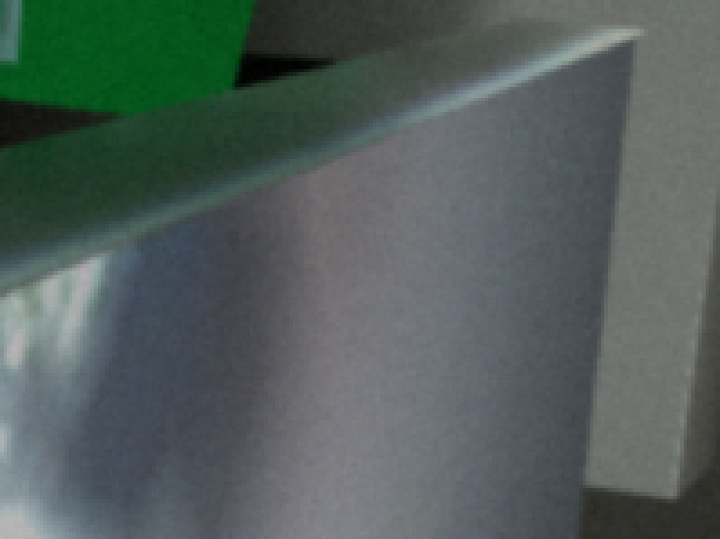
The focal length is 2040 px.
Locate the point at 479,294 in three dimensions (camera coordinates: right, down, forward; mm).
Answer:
(91, 20, 1602)

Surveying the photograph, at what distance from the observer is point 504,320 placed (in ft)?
5.665

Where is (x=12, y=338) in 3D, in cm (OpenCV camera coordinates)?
(-12.5, 2.4, 73.1)

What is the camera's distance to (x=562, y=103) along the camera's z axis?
6.125 feet

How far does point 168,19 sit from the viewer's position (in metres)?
2.060

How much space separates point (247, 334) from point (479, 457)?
0.708 meters

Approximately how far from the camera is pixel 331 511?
4.035 ft

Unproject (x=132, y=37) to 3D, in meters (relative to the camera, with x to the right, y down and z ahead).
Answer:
(-0.219, -0.223, 1.968)

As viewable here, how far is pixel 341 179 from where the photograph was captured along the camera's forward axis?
1.156 meters

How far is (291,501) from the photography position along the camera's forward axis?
113.7cm

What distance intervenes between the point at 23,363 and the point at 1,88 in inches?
38.51

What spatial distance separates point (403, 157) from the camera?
1295 mm

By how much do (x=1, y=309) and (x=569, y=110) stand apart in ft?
4.084

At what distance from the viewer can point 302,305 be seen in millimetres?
1108

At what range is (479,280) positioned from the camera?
1.595 meters
